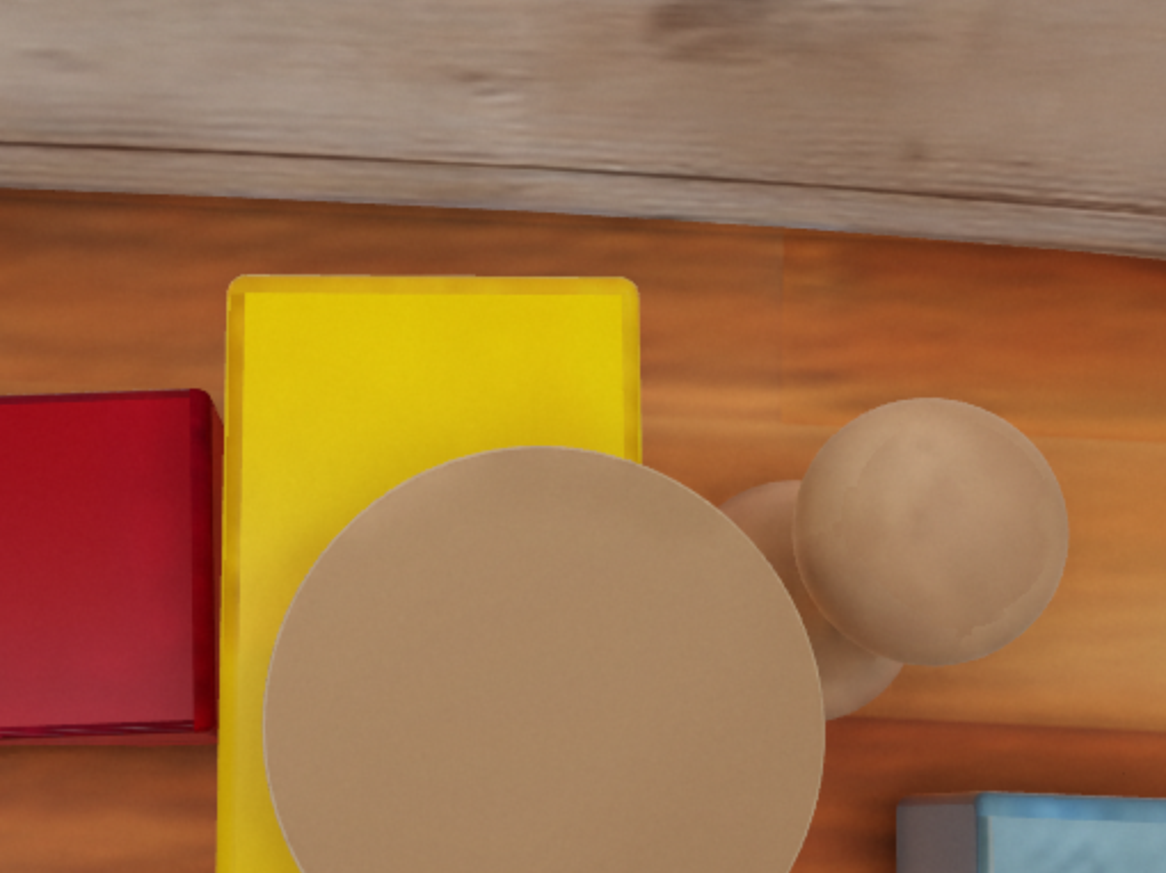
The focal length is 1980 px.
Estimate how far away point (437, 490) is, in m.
0.102
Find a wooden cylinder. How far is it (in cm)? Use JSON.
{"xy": [476, 801], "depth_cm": 9.9}
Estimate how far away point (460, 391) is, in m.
0.133
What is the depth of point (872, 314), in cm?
20.5
